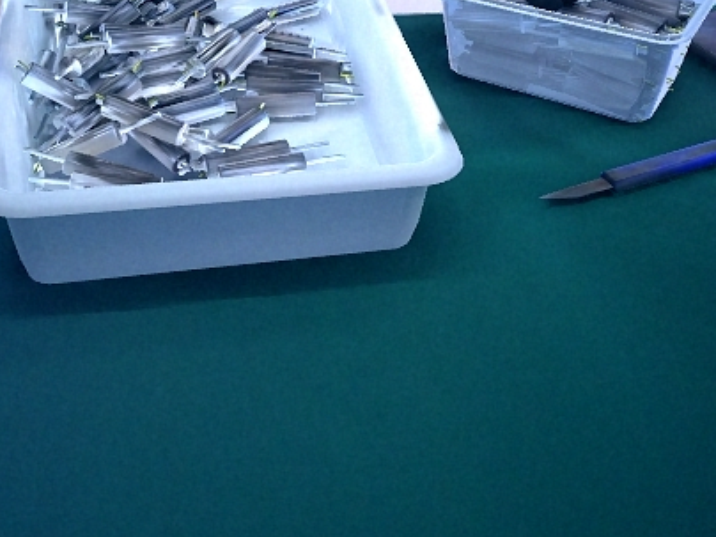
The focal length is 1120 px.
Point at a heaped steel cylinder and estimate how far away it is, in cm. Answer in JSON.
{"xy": [124, 41], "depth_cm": 71.5}
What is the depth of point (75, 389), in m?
0.518
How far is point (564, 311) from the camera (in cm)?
58.0
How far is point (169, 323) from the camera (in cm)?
55.9
